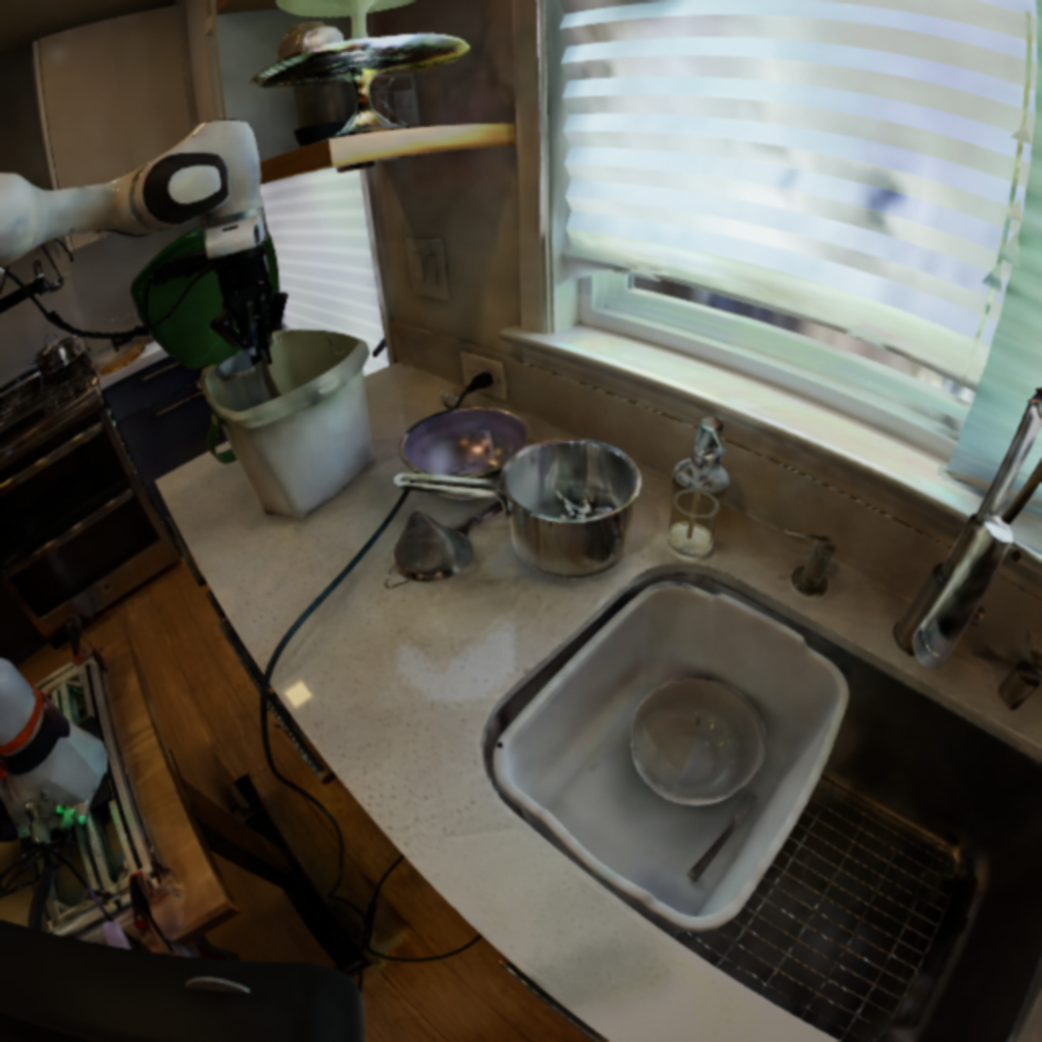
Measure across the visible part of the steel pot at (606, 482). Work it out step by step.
Actual span ~ 29.4 cm
Edge pixels: (394, 477), (633, 518)
Span in pixels = sqrt((633 - 394)**2 + (518 - 477)**2) = 242 px
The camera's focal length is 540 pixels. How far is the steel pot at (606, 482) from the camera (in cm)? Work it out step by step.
Depth = focal length * actual span / span in pixels = 540 * 29.4 / 242 = 65.6 cm
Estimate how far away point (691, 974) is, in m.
0.31
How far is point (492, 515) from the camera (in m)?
0.76
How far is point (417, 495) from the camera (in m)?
0.81
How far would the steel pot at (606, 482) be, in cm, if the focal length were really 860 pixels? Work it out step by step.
Depth = focal length * actual span / span in pixels = 860 * 29.4 / 242 = 104.5 cm
